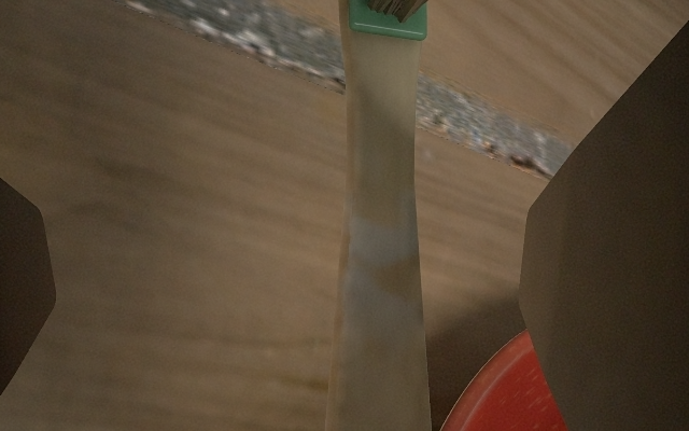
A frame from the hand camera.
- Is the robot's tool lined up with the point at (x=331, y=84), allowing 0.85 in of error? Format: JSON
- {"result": false}
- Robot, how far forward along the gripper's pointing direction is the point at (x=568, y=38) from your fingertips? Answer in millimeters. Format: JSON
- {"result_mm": 252}
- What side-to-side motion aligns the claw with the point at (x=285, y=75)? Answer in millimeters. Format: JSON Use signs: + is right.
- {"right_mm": -11}
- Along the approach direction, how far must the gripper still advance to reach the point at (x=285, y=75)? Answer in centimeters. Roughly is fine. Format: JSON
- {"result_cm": 16}
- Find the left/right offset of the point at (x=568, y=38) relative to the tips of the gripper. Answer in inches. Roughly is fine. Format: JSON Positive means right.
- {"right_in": 4}
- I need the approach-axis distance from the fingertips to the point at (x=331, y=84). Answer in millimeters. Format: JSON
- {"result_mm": 170}
